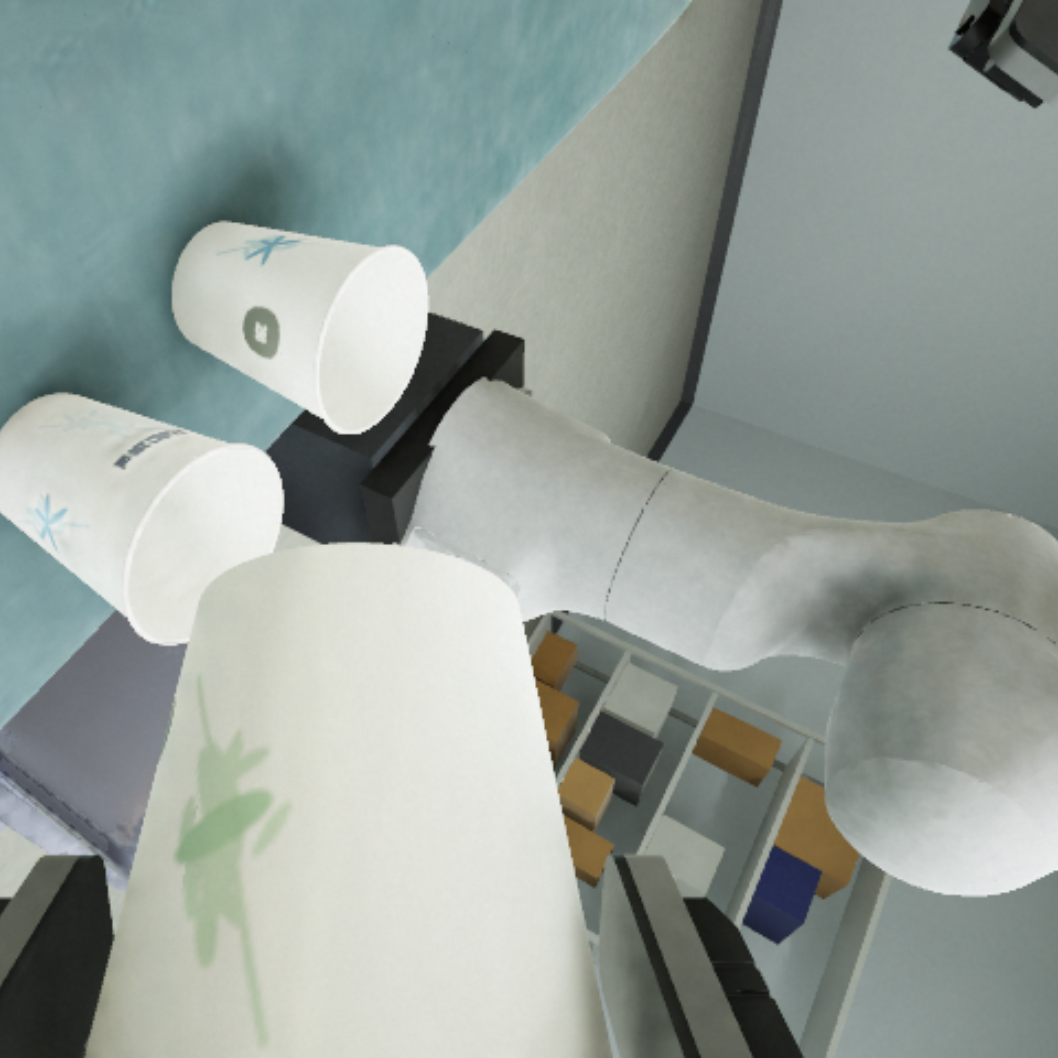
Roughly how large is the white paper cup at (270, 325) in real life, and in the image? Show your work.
True size ≈ 9.9 cm
Edge pixels: (174, 312), (420, 346)
Size in pixels = √((420 - 174)² + (346 - 312)²) = 248 px
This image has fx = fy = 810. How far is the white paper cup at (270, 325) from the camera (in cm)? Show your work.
Distance from the camera = focal length × true size / size in pixels = 810 × 9.9 / 248 = 32.3 cm
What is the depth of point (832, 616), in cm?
49.7
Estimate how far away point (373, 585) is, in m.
0.108
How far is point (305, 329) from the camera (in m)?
0.281
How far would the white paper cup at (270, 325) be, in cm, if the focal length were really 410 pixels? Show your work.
Distance from the camera = focal length × true size / size in pixels = 410 × 9.9 / 248 = 16.4 cm
